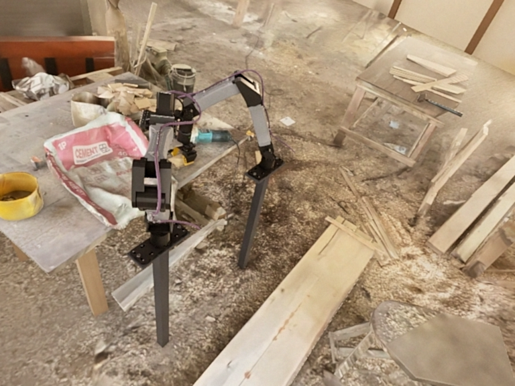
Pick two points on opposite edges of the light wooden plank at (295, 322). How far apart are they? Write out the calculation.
True size ≈ 34.0 cm
Endpoints: (266, 299), (318, 339)
Size in the image = √((318 - 266)² + (339 - 299)²) = 66 px
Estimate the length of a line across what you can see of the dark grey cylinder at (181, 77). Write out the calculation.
True size ≈ 27.6 cm
Endpoints: (164, 75), (195, 79)
Size in the image = √((195 - 164)² + (79 - 75)²) = 31 px
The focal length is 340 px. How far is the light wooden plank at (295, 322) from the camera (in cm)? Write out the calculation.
Distance from the camera = focal length × true size / size in the image = 340 × 34.0 / 66 = 175.2 cm
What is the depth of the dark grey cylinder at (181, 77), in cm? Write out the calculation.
Distance from the camera = focal length × true size / size in the image = 340 × 27.6 / 31 = 302.7 cm
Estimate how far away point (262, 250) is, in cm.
222.0
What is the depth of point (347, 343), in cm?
189.9
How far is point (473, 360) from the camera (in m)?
1.462
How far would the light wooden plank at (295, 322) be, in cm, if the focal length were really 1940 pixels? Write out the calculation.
Distance from the camera = focal length × true size / size in the image = 1940 × 34.0 / 66 = 999.4 cm
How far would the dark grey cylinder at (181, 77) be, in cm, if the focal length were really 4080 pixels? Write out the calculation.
Distance from the camera = focal length × true size / size in the image = 4080 × 27.6 / 31 = 3632.5 cm
